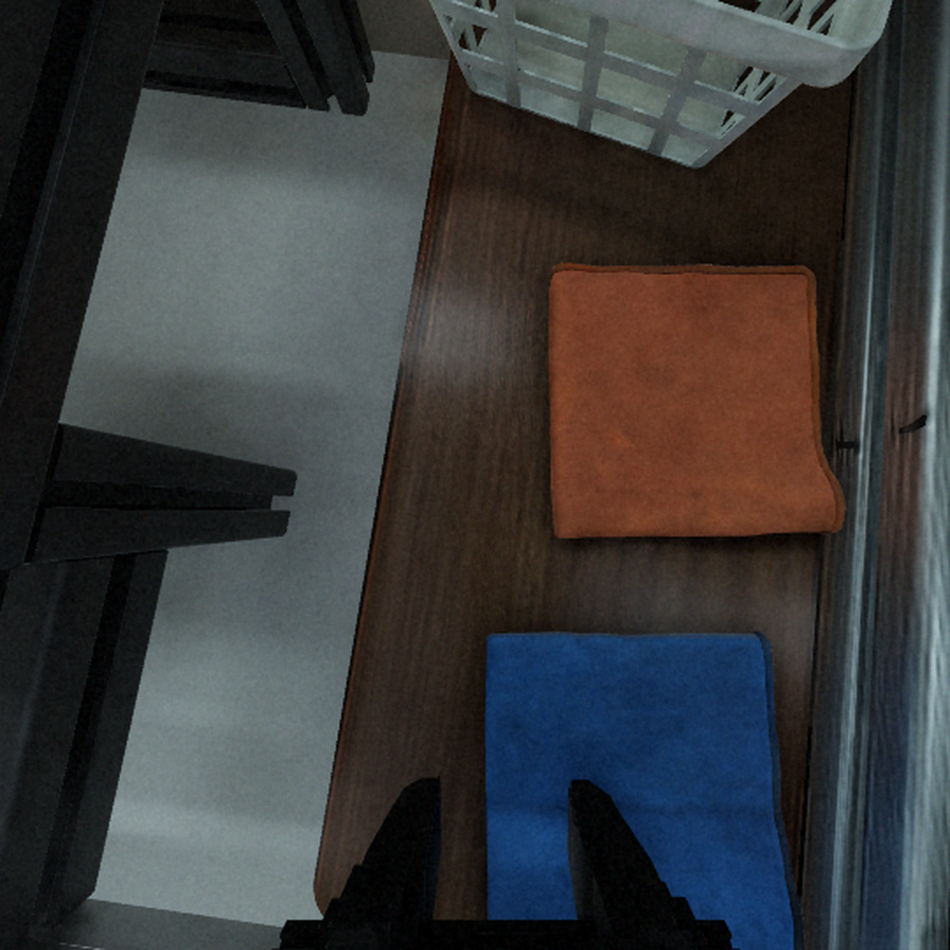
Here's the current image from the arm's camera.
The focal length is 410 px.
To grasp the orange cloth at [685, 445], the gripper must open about 10 cm.
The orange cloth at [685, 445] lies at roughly 15 cm from the camera.
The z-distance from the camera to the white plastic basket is 17 cm.
